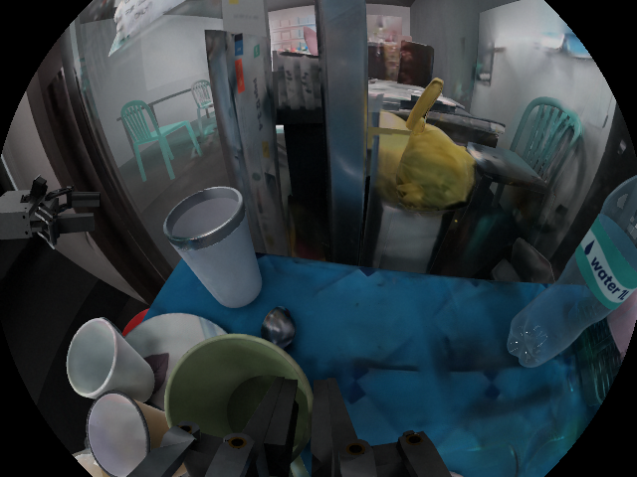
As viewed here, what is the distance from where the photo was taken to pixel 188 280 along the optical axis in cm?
30.3

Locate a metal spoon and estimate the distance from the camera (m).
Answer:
(278, 331), 0.245 m

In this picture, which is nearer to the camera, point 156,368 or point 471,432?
point 471,432

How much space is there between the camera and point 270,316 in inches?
10.01

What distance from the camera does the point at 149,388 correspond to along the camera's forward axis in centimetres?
16.5

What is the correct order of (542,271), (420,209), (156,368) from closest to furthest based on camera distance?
(156,368)
(420,209)
(542,271)

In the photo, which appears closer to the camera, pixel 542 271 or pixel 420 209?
pixel 420 209

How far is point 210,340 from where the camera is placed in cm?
10.7

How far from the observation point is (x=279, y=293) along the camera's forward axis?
0.935 ft

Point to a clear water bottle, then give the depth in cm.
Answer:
(548, 315), 13.0 cm

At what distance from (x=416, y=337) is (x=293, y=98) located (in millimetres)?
408

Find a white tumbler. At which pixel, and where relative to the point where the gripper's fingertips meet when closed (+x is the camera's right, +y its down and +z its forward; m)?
(218, 264), offset (-0.090, -0.063, 0.098)

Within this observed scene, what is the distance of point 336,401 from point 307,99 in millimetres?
405

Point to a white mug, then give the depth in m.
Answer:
(101, 341), 0.154 m

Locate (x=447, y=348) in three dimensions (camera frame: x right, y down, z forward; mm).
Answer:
(150, 128, 212)

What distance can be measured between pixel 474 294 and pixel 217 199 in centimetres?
35.8

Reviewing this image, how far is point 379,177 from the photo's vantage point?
450 mm

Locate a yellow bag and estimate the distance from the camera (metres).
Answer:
(452,180), 0.308 metres

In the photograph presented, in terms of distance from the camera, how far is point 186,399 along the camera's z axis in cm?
9.5

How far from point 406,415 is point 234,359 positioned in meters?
0.177

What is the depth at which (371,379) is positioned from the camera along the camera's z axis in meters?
0.200

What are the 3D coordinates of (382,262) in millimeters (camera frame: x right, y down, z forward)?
(141, 53, 481)
